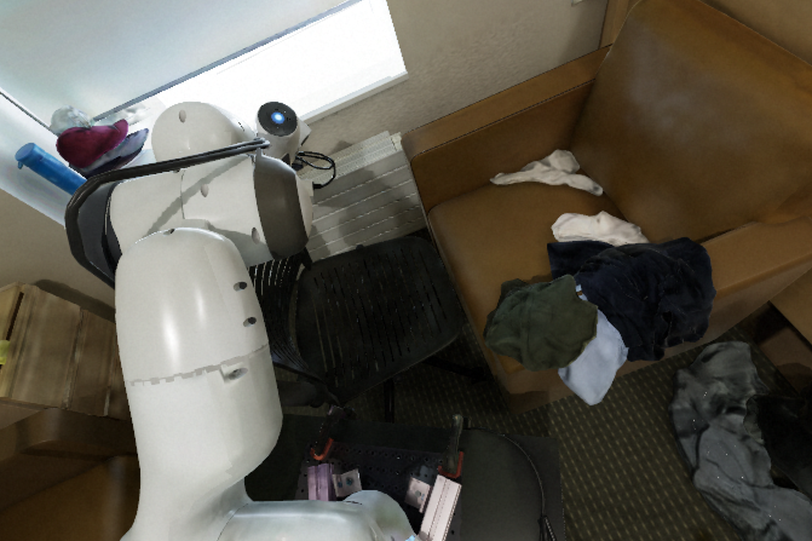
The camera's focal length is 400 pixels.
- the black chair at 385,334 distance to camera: 1179 millimeters.
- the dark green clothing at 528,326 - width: 175 millimeters.
